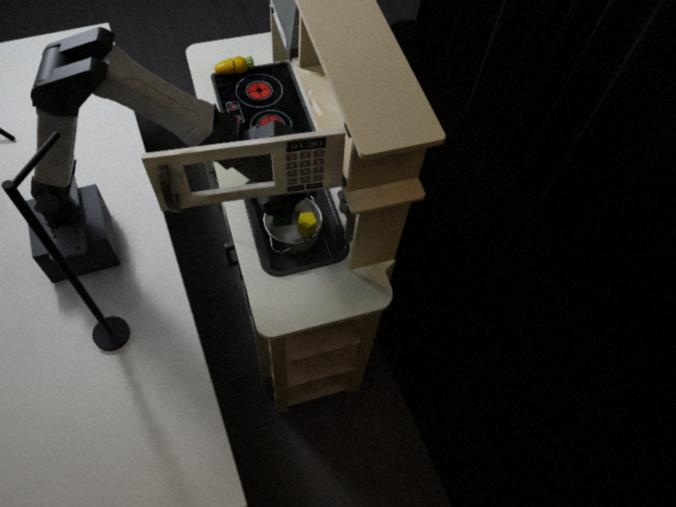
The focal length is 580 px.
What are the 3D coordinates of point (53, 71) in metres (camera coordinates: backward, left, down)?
(-0.820, 0.399, -0.255)

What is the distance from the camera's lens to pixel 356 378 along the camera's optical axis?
1485 mm

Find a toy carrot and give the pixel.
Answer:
[246,62]

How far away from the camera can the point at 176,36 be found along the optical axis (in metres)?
2.270

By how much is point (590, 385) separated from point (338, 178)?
113.4cm

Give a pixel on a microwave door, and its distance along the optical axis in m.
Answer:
[224,175], 0.851 m

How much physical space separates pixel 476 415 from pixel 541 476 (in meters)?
0.217

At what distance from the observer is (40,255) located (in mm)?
1126

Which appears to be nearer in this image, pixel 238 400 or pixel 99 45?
pixel 99 45

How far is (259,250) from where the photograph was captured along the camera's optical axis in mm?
1149

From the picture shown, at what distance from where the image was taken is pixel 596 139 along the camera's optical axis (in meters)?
1.564

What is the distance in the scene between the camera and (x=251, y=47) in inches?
57.14

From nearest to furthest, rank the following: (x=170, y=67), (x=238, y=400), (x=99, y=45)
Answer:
1. (x=99, y=45)
2. (x=238, y=400)
3. (x=170, y=67)

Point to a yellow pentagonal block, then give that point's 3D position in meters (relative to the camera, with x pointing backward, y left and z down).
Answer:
[304,230], at (-1.226, 0.071, -0.049)

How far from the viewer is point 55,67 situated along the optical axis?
83.3 centimetres

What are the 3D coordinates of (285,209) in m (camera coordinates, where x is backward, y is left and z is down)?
(-1.146, 0.103, -0.085)

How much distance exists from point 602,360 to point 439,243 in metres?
0.580

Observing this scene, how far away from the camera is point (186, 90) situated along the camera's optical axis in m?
2.129

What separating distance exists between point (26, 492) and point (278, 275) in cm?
57.6

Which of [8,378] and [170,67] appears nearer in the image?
[8,378]
